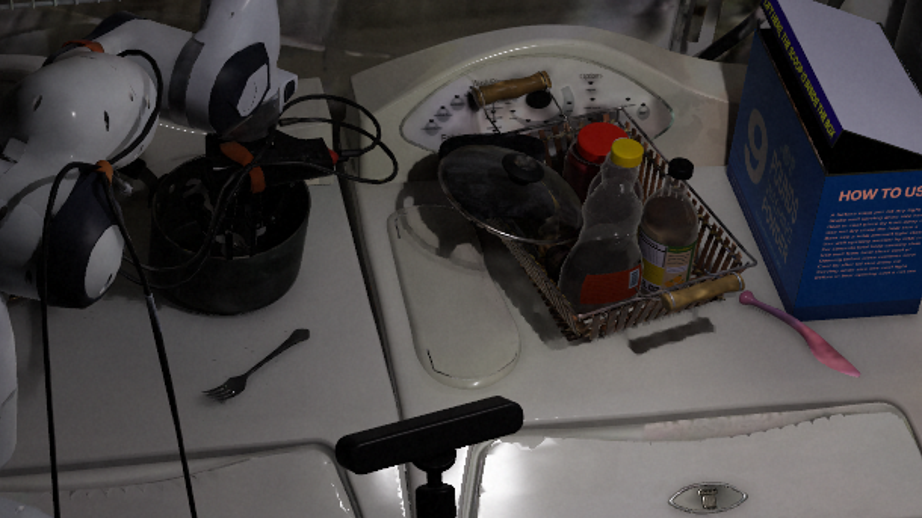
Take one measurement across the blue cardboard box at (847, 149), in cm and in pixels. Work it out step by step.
Actual size ~ 38.1 cm
Edges: (813, 320), (873, 21)
Size in the image = sqrt((873 - 813)**2 + (320 - 21)**2) = 305 px
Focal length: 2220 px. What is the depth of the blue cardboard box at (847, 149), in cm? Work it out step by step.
Distance from the camera = focal length * actual size / size in the image = 2220 * 38.1 / 305 = 277.3 cm
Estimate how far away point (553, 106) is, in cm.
284.8
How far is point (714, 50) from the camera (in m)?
3.209
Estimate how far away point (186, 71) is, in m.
2.222
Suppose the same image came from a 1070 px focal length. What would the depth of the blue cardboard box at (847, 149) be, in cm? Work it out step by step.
Distance from the camera = focal length * actual size / size in the image = 1070 * 38.1 / 305 = 133.7 cm
